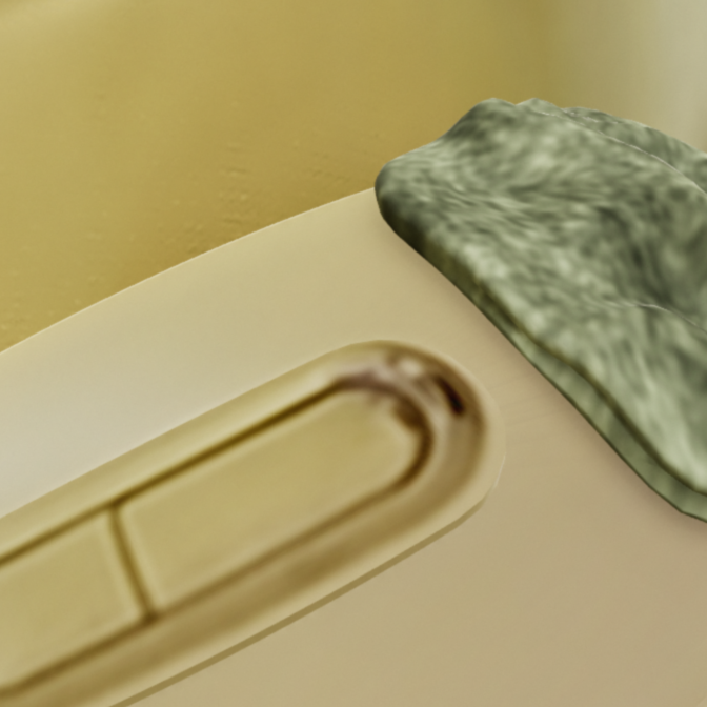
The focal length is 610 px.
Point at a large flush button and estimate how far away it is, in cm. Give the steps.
Pixel: (297, 498)
Endpoints: (131, 561), (418, 413)
Apparent size = sqrt((418 - 131)^2 + (561 - 413)^2) = 323 px
Real size ≈ 5.6 cm
Depth = focal length * real size / apparent size = 610 * 5.6 / 323 = 10.6 cm
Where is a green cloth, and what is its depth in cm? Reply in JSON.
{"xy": [657, 284], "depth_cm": 10.9}
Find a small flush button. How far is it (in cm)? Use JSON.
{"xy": [80, 589], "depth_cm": 8.9}
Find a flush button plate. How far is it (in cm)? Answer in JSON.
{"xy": [464, 444], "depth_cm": 10.2}
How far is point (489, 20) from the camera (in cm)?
27.4
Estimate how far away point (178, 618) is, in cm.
8.5
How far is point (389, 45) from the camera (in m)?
0.260
